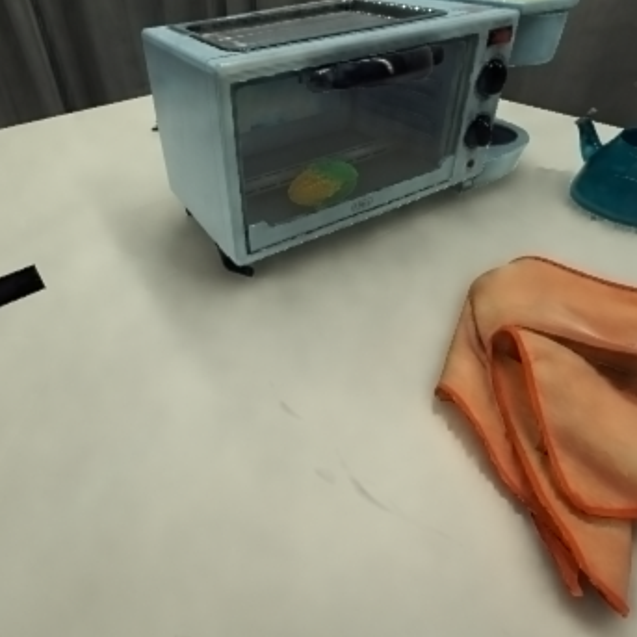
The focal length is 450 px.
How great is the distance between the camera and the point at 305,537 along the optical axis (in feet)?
0.91

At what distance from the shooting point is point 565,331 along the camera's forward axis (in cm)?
33.0

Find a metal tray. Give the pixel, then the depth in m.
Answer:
[348, 21], 0.408 m

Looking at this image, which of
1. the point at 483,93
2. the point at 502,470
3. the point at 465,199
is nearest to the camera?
the point at 502,470

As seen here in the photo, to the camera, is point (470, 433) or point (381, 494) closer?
point (381, 494)

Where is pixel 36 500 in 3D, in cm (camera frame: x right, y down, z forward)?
(-17.5, 10.5, 27.6)

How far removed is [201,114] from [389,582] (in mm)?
316

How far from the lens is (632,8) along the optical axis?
75.2cm

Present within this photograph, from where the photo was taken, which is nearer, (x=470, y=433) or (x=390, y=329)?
(x=470, y=433)

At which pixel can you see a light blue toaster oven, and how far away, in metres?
[346, 147], 0.377 metres

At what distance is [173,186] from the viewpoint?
1.523ft

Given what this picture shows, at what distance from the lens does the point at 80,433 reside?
307 mm

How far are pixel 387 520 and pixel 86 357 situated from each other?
246 mm

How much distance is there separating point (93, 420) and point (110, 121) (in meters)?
0.65

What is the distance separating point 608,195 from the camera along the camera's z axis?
1.625 feet

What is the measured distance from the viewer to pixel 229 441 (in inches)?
12.26

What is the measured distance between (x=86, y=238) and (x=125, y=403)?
0.790 ft

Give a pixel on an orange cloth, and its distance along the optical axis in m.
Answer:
(543,363), 0.317 m

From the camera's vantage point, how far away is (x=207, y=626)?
9.68 inches

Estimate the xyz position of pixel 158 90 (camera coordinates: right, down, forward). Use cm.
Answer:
(-15.8, -22.2, 37.7)

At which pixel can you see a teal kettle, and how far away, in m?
[611, 186], 0.490 m
